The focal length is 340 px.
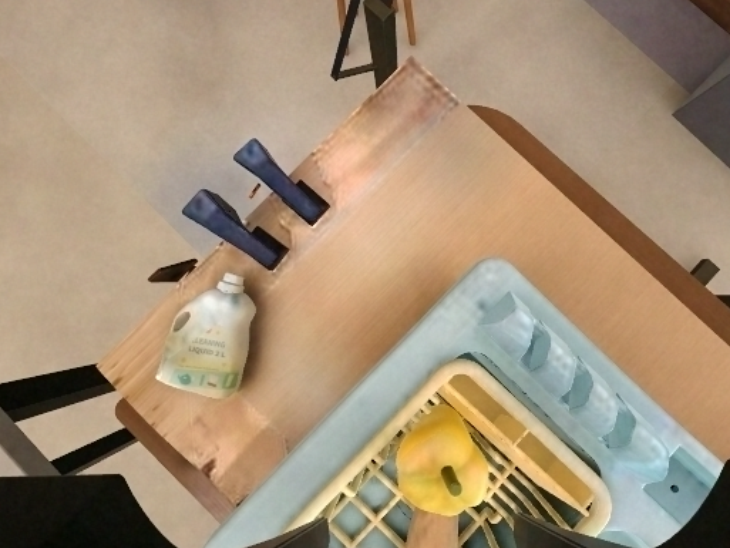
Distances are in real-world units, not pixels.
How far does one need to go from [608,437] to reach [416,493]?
0.12 metres

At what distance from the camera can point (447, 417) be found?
0.646ft

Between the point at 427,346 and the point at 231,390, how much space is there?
167mm

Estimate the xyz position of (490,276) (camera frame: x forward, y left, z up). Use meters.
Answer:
(0.204, -0.080, -0.003)

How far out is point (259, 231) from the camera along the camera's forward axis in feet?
1.00

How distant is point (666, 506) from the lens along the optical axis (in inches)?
8.32

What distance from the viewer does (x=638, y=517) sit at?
0.596ft

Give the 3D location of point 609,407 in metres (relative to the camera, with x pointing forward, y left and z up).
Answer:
(0.173, -0.137, -0.076)

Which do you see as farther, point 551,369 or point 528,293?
point 528,293

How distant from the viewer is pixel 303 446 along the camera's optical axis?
0.21 meters

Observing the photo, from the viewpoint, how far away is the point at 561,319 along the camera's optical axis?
196 mm

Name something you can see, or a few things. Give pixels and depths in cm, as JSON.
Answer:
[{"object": "white detergent bottle", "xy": [204, 342], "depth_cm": 28.4}, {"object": "yellow bell pepper", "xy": [447, 483], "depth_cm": 16.5}, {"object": "blue clamp", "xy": [217, 209], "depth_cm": 27.2}, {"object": "yellow dish rack", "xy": [540, 449], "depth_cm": 22.4}]

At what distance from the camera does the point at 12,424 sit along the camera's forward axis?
0.37m

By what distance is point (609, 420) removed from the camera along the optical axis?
0.17 metres

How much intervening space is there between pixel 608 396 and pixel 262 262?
25.6cm

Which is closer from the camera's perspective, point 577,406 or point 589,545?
point 589,545

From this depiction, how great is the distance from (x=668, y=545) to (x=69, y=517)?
0.281 ft

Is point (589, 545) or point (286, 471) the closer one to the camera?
point (589, 545)
